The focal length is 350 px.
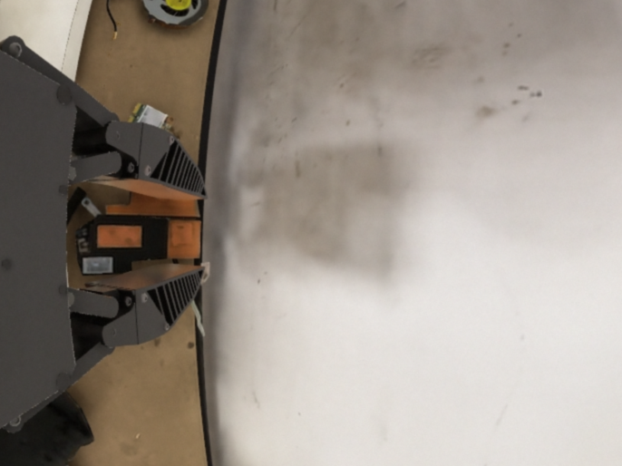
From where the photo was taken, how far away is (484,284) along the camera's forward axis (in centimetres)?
10.2

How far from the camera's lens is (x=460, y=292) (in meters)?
0.109

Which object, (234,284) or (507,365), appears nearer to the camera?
(507,365)

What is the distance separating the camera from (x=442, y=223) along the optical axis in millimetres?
116

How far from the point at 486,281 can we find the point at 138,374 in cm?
20.1

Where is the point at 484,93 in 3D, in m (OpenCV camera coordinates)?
(0.058, -0.047, 0.103)

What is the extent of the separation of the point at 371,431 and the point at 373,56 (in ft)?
0.533

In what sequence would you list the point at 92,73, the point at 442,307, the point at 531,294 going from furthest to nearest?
1. the point at 92,73
2. the point at 442,307
3. the point at 531,294

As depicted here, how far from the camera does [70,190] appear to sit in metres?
0.165

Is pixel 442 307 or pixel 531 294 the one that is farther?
pixel 442 307

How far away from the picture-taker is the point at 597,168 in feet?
0.247

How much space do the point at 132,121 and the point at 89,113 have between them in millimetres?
101

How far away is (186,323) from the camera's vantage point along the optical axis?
21.4cm

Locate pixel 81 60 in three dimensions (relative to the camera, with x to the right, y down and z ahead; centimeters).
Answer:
(-13.5, -10.1, 16.0)

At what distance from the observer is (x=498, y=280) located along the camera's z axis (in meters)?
0.099

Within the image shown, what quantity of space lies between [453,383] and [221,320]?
6.80 inches

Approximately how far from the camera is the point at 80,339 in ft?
0.337
